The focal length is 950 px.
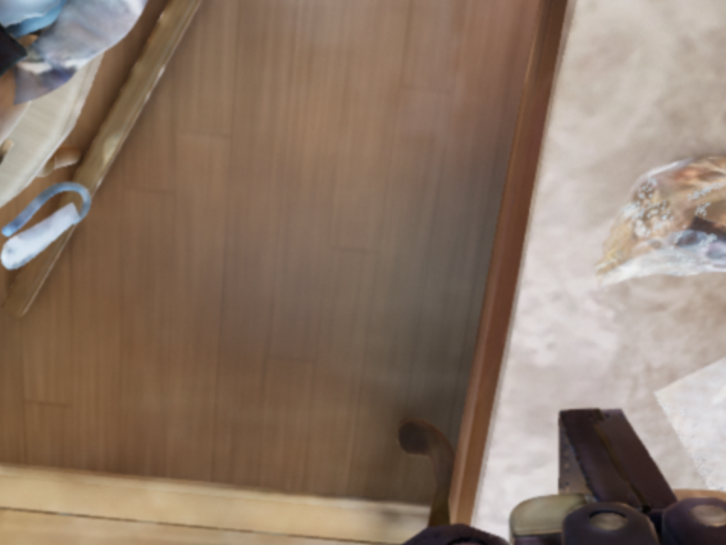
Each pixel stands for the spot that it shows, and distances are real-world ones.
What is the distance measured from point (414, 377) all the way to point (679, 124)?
0.721 metres

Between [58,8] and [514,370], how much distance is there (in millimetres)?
334

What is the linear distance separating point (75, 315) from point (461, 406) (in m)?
0.467

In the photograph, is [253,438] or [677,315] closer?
[677,315]

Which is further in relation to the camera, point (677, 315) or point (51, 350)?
point (51, 350)

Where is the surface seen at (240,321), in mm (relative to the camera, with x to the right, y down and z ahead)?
(-142, 57, 1113)

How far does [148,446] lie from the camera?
1184mm

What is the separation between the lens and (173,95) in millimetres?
1009

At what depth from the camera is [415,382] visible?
1142 mm

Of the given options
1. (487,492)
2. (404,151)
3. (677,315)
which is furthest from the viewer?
(404,151)

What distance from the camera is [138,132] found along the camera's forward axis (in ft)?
3.365

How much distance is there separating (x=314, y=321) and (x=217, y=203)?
0.177m

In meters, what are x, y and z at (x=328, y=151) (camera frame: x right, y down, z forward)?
(-0.037, -0.130, 1.030)

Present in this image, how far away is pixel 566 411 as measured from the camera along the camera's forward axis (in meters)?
0.161

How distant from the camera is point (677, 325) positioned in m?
0.494

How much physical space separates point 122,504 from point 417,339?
0.410 metres

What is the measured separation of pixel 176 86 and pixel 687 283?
66.5 cm

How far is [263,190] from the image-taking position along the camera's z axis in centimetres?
104.9

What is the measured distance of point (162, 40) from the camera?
3.093ft

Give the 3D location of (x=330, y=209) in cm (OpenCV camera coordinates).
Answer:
(-3.6, -6.9, 105.7)

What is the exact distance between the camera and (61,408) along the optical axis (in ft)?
3.819

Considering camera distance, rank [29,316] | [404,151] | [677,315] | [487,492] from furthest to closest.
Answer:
[29,316] → [404,151] → [487,492] → [677,315]
